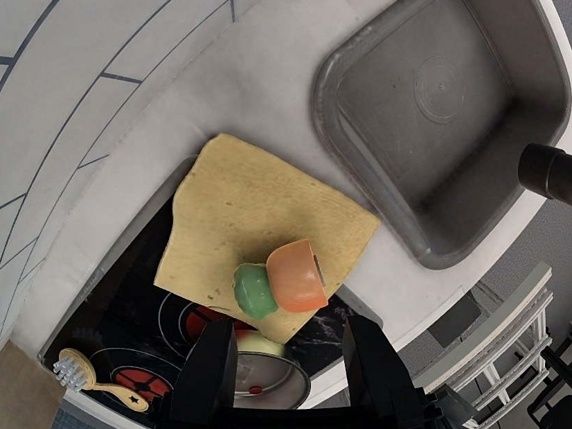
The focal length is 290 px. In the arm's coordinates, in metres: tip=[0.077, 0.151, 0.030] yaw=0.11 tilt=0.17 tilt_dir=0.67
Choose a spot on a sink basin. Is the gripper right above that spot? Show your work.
Sink basin: at (472, 57)
Spot straight below the gripper: (286, 306)
Offset right in the image ≈ 0.197 m
Offset up in the image ≈ 0.157 m
Image right, in the arm's axes = (cos(yaw), sin(yaw)) = (cos(0.11), sin(0.11)) = (0.994, 0.110)
Image up, in the arm's axes = (-sin(yaw), cos(yaw)) = (-0.110, 0.994)
Move = offset right × image right + offset up × image up = 0.197 × (0.994, 0.110) + 0.157 × (-0.110, 0.994) = (0.179, 0.178) m
New position = tip + move = (0.077, 0.151) + (0.179, 0.178) = (0.256, 0.329) m
Distance to move = √(0.179² + 0.178²) = 0.252 m
Lined up (within 0.02 m)? 0.252 ≥ 0.02, so no
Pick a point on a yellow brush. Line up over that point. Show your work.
Yellow brush: at (67, 359)
Spot straight below the gripper: (286, 306)
Offset right in the image ≈ -0.180 m
Offset up in the image ≈ -0.086 m
Image right, in the arm's axes = (cos(yaw), sin(yaw)) = (cos(0.11), sin(0.11)) = (0.994, 0.110)
Image up, in the arm's axes = (-sin(yaw), cos(yaw)) = (-0.110, 0.994)
Move = offset right × image right + offset up × image up = -0.180 × (0.994, 0.110) + (-0.086) × (-0.110, 0.994) = (-0.169, -0.105) m
New position = tip + move = (0.077, 0.151) + (-0.169, -0.105) = (-0.092, 0.046) m
Distance to move = √((-0.169)² + (-0.105)²) = 0.199 m
Lined up before the move (within 0.02 m)? 0.199 ≥ 0.02, so no
